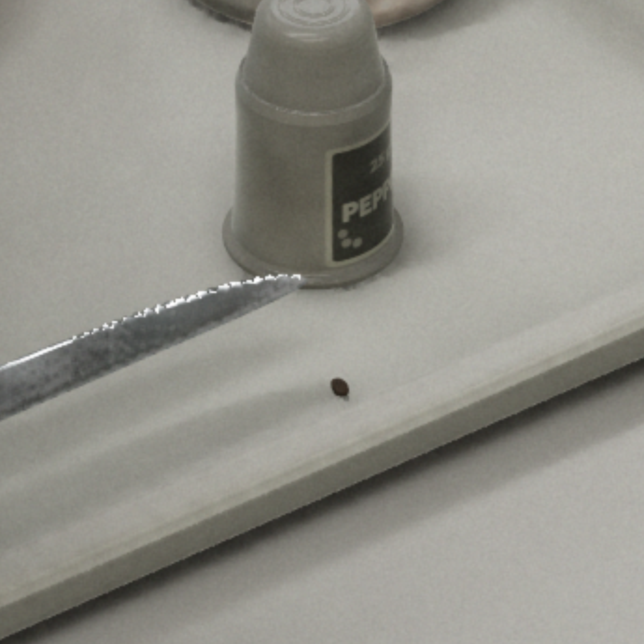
I'd like the distance from the camera to the surface at x=2, y=208. Answer in feet. Leave out the unit. Answer: 4.2
Does the grey shaker near x=295, y=68 fall at a range of less than 3 feet from the camera? Return a boolean. Answer: False
From where this photo was taken, how far away is the surface at x=331, y=6 in feet? Leave out the unit. Answer: 4.0
Quick one: depth of the surface at x=122, y=396 in feet? Leave out the unit. Answer: 4.0
